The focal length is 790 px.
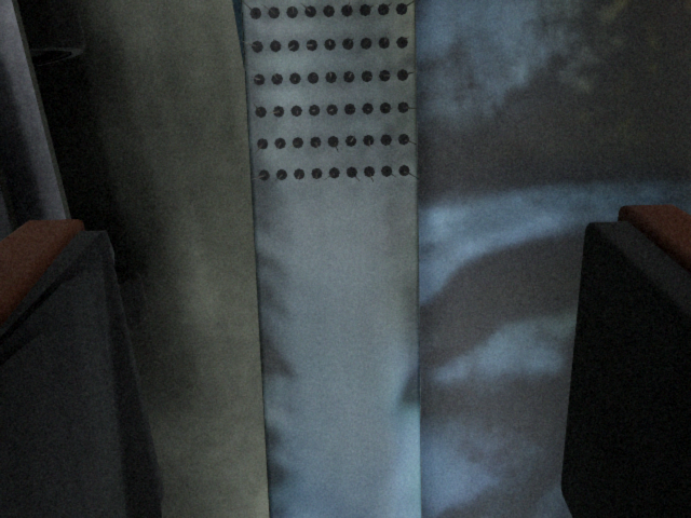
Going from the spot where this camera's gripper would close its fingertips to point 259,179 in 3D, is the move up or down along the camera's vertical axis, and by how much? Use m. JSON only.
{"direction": "up", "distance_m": 0.021}

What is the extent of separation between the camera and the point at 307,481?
0.433 feet

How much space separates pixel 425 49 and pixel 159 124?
725mm

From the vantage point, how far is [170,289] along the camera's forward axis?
84.9 centimetres

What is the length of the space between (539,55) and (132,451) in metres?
0.093

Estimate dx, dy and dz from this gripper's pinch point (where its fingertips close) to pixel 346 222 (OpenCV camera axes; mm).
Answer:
(-1, -15, 58)

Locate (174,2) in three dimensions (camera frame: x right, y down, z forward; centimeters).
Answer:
(-17.1, -25.7, 79.0)

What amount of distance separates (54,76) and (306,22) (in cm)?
75.8

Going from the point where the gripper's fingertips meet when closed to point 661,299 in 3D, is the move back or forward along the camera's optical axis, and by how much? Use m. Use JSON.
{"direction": "back", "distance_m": 0.018}

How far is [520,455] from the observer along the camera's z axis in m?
0.141

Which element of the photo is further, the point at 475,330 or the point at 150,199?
the point at 150,199

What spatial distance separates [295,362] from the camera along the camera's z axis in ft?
0.419

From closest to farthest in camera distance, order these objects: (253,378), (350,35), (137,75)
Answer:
(350,35) → (137,75) → (253,378)

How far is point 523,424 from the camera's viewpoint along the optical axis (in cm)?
14.0

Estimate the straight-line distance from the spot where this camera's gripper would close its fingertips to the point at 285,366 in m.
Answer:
0.064

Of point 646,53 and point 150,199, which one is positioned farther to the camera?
point 150,199

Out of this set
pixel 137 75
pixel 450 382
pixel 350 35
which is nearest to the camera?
pixel 350 35

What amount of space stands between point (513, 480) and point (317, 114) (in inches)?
2.91

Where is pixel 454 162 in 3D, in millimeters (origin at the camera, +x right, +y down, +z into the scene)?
(18, -16, 130)

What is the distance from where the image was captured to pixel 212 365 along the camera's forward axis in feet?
2.846

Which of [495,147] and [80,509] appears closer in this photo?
[80,509]

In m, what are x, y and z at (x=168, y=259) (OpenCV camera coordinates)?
(-0.188, 0.001, 0.843)

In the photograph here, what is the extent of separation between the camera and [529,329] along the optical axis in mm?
136

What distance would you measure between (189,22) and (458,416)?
72.9 centimetres

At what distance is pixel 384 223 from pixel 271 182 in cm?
1.9

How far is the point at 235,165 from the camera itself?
82.4 cm

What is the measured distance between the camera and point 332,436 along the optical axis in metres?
0.130
